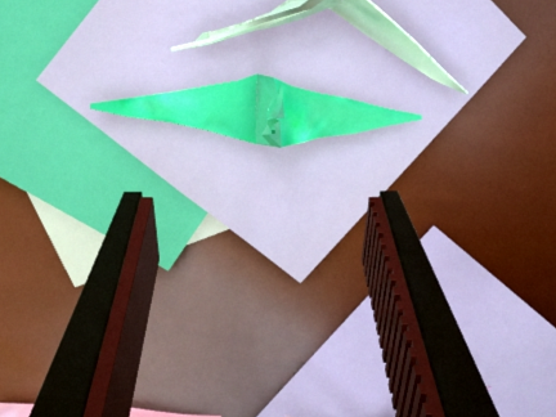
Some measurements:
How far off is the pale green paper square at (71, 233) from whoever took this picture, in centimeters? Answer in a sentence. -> Seen from the camera, the pale green paper square at (71, 233) lies at a depth of 27.3 cm.
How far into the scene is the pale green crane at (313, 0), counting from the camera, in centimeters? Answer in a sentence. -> The distance from the camera to the pale green crane at (313, 0) is 22.9 cm.
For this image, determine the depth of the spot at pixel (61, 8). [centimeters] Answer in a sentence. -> The camera sees the spot at pixel (61, 8) at a depth of 24.1 cm.
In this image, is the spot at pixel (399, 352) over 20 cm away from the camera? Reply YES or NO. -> NO
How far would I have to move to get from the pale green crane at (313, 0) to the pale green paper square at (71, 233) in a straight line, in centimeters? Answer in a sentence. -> The distance from the pale green crane at (313, 0) to the pale green paper square at (71, 233) is 14.2 cm.
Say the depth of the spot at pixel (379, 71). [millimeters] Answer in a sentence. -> The spot at pixel (379, 71) is at a depth of 266 mm.
